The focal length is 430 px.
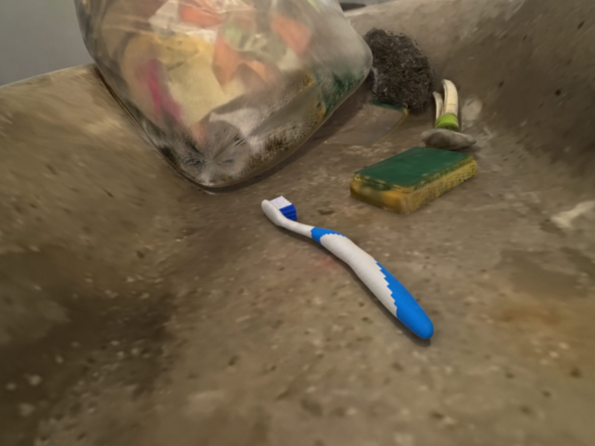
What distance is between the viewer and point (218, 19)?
0.368 metres

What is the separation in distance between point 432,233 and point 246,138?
18.6 centimetres

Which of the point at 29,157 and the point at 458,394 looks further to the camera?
the point at 29,157

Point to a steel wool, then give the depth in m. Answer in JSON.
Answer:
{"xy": [403, 85], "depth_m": 0.517}

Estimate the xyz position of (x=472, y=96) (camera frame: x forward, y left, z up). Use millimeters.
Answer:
(480, -198, 143)

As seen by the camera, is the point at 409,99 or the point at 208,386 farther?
the point at 409,99

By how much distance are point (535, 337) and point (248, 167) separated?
276 mm

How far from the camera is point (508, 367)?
0.177 m

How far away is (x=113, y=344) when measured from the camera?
0.754 feet

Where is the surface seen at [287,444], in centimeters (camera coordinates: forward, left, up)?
(16.2, 0.4, -8.4)

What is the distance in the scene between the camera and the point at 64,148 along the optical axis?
0.327 meters

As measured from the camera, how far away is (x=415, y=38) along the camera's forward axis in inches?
22.38

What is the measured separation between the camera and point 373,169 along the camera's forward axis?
34.8cm

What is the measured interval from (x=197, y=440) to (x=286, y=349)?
5.7 cm

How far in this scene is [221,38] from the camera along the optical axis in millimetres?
366

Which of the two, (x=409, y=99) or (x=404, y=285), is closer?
(x=404, y=285)

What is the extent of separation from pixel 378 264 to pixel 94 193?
0.719 ft

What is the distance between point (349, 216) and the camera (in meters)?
0.321
